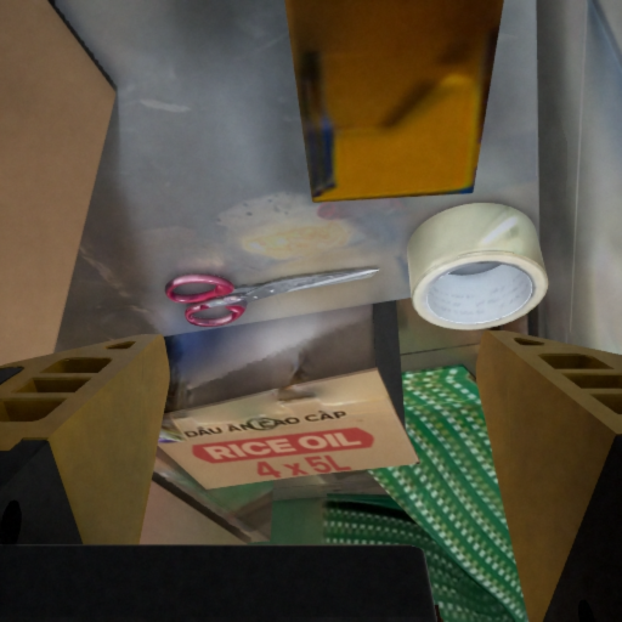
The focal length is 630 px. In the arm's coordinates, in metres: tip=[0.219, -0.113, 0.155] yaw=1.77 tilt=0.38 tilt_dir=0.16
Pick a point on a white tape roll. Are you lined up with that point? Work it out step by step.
White tape roll: at (482, 304)
Spot straight below the gripper: (325, 134)
Gap right in the picture ≈ 0.130 m
Gap up in the picture ≈ -0.277 m
Picture right, in the arm's axes = (cos(yaw), sin(yaw)) = (cos(1.77), sin(1.77)) = (-0.198, 0.980)
Picture up, in the arm's axes = (-sin(yaw), cos(yaw)) = (-0.980, -0.198)
Move = gap right · picture right + gap up · picture up = 0.130 · (-0.198, 0.980) + (-0.277) · (-0.980, -0.198) = (0.246, 0.182) m
Target = tip + move = (0.219, -0.113) + (0.246, 0.182) = (0.465, 0.069) m
Distance to move = √(0.246² + 0.182²) = 0.306 m
Lined up (within 0.02 m)? 0.306 ≥ 0.02, so no
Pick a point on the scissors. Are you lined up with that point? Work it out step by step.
Scissors: at (225, 297)
Spot straight below the gripper: (325, 134)
Gap right in the picture ≈ -0.082 m
Gap up in the picture ≈ -0.311 m
Picture right, in the arm's axes = (cos(yaw), sin(yaw)) = (cos(1.77), sin(1.77)) = (-0.198, 0.980)
Picture up, in the arm's axes = (-sin(yaw), cos(yaw)) = (-0.980, -0.198)
Move = gap right · picture right + gap up · picture up = -0.082 · (-0.198, 0.980) + (-0.311) · (-0.980, -0.198) = (0.321, -0.019) m
Target = tip + move = (0.219, -0.113) + (0.321, -0.019) = (0.540, -0.132) m
Distance to move = √(0.321² + (-0.019)²) = 0.322 m
Lined up (within 0.02 m)? 0.322 ≥ 0.02, so no
